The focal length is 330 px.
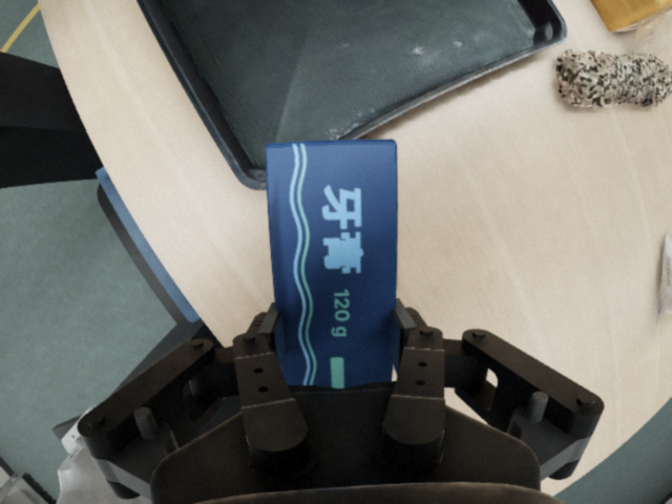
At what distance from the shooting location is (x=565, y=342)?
266mm

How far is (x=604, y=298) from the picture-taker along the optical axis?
25.6cm

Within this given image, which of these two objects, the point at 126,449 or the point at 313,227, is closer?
the point at 126,449

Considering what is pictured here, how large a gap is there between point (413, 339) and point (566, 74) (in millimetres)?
252

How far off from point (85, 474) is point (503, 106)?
0.502m

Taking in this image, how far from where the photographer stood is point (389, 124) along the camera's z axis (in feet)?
0.725

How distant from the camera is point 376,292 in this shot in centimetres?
13.5

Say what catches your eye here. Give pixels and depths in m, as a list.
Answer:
- dark blue box [322, 250]: 0.131 m

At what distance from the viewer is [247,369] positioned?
81mm

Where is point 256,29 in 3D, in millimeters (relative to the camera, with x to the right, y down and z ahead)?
(-59, -165, 198)

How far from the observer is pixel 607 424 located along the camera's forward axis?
30.3cm

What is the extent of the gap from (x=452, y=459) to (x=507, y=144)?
0.240 metres

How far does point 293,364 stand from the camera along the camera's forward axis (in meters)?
0.144

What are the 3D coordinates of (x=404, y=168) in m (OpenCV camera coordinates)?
(0.050, -0.061, 0.228)

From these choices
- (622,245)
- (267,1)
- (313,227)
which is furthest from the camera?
(622,245)

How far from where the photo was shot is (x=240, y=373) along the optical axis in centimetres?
7.9

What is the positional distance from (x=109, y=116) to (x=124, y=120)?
18mm

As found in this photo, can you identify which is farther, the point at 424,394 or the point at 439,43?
the point at 439,43
